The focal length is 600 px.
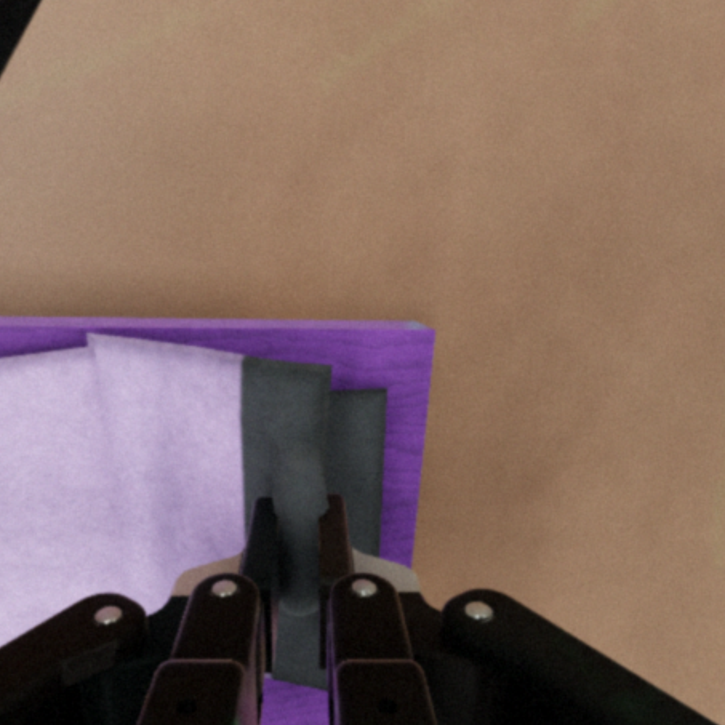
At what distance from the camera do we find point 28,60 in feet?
0.749

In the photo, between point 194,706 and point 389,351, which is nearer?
point 194,706

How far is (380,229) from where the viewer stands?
279mm

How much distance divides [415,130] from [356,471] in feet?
0.509

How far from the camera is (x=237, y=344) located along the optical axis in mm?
191

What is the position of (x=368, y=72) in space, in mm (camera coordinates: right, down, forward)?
(1, -120, 264)

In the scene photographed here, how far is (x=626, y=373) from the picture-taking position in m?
0.332

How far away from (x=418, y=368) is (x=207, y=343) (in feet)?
0.237

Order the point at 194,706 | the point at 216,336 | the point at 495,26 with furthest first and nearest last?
the point at 495,26 → the point at 216,336 → the point at 194,706

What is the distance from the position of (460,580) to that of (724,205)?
23.5 cm

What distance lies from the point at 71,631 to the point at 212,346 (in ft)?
0.369

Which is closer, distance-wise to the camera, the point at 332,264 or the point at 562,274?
the point at 332,264

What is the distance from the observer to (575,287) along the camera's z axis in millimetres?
313

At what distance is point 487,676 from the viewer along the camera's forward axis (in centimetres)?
9.2

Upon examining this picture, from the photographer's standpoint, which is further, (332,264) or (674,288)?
(674,288)

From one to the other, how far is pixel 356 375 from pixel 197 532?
7.3 centimetres

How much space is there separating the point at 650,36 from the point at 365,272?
0.535 ft

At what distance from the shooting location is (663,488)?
1.173ft

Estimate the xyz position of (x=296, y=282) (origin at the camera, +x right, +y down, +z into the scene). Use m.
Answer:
(-0.030, -0.035, 0.274)

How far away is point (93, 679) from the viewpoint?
8.7 centimetres

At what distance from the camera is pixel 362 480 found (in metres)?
0.208

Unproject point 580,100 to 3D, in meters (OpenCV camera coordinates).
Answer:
(0.096, -0.116, 0.292)

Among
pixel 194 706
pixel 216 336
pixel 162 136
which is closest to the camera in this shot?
pixel 194 706
